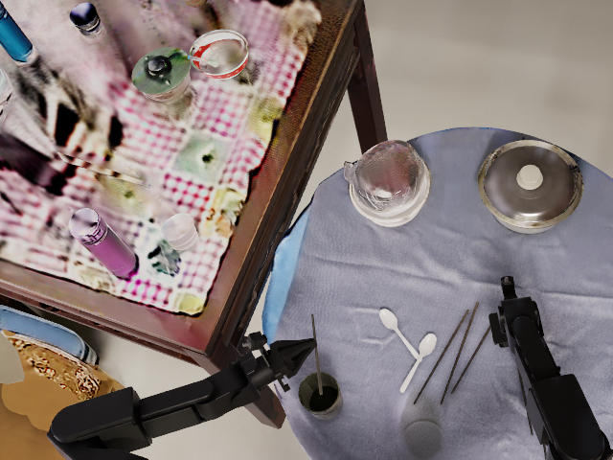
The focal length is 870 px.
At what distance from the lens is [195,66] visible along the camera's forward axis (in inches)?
81.54

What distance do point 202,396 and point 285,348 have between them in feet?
0.609

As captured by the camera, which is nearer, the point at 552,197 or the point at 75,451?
the point at 75,451

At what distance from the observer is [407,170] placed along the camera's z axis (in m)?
1.987

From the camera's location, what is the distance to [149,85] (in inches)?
80.82

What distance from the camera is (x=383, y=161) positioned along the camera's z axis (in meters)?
1.998

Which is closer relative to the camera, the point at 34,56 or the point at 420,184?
the point at 420,184

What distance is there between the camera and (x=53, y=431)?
1.662 meters

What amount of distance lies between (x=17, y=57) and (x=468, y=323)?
4.237 feet

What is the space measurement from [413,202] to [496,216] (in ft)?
0.655

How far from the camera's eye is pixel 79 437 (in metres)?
1.647

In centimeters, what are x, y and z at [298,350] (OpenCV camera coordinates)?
(-1.6, 23.5, 170.7)

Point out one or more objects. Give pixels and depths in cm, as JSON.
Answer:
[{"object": "cooking pot", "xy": [499, 217], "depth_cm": 196.1}, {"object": "clear plastic bag", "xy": [379, 167], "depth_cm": 199.4}, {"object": "blue flask", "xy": [21, 54], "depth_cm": 219.6}, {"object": "purple bottle", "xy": [86, 218], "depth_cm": 175.7}, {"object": "pot lid", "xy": [532, 183], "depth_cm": 194.0}]

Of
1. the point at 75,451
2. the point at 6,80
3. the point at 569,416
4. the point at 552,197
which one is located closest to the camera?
the point at 569,416

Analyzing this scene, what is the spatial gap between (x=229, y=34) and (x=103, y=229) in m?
0.607

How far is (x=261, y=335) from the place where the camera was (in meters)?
1.657

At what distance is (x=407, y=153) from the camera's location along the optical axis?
79.17 inches

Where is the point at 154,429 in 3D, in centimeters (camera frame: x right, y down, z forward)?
(-29.5, 38.7, 169.5)
